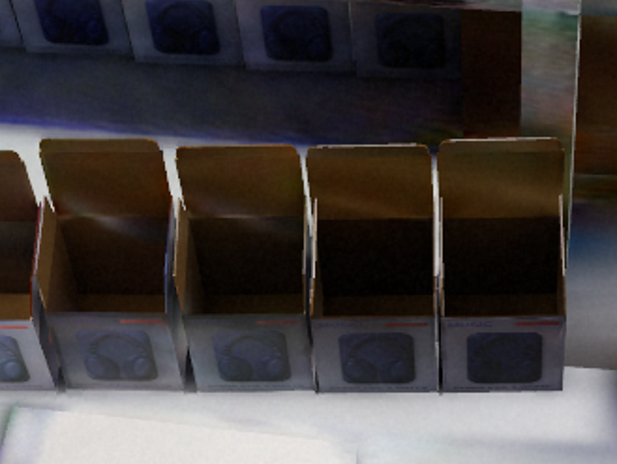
Need depth of the product box seen at <364, 262> from the camera. Give it in meters. Reply in plain English. The camera is 1.94 meters from the product box seen at <364, 262>.
Estimate how far from the lens point <169, 401> is. Give it in meters. Reply in plain English. I'd estimate 1.95 meters.
If I'm looking through this camera, how far away is point <55, 232>, in meters? Reply in plain English. Its depth is about 1.89 meters.
Say the depth of point <96, 15>. Give it in meters. Reply in plain English. It's 2.07 meters away.
Guess how far point <529, 397> is from the lens. Give it in meters. Reply in plain English. 1.93 meters.
I'm wondering how far the product box seen at <364, 262> is from point <169, 401>. Give it in meters. Reply in plain English. The distance is about 0.19 meters.
Measure how far point <55, 200> and point <96, 15> are from each other. Give it in meters. Reply in plain English. Just about 0.25 meters.
